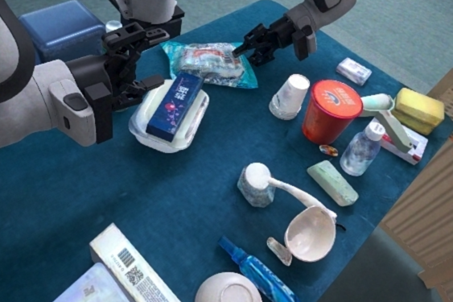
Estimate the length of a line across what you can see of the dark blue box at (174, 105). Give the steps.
Real size: about 6.2 cm
Edge pixels: (162, 99), (187, 112)
Size in pixels = sqrt((187 - 162)^2 + (112 - 99)^2) = 28 px
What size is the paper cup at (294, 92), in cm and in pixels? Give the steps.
Real size: about 9.8 cm
Edge pixels: (280, 110), (306, 79)
Size in pixels = sqrt((306 - 280)^2 + (110 - 79)^2) = 40 px
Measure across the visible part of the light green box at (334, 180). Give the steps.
Real size: about 4.8 cm
Edge pixels: (325, 190), (341, 174)
Size in pixels = sqrt((341 - 325)^2 + (190 - 174)^2) = 23 px
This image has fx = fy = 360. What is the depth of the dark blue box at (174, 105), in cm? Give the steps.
Depth = focal length * real size / size in pixels = 360 * 6.2 / 28 = 79.7 cm
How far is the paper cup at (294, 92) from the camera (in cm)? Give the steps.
Depth = focal length * real size / size in pixels = 360 * 9.8 / 40 = 88.2 cm
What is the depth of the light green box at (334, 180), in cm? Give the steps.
Depth = focal length * real size / size in pixels = 360 * 4.8 / 23 = 75.1 cm
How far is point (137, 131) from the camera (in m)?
0.736
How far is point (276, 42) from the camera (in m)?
0.963
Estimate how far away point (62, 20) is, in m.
1.004
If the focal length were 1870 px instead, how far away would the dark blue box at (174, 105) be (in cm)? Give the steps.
Depth = focal length * real size / size in pixels = 1870 * 6.2 / 28 = 414.1 cm
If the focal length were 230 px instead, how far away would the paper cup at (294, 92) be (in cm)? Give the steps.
Depth = focal length * real size / size in pixels = 230 * 9.8 / 40 = 56.4 cm
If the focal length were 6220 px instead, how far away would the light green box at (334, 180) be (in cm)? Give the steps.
Depth = focal length * real size / size in pixels = 6220 * 4.8 / 23 = 1298.1 cm
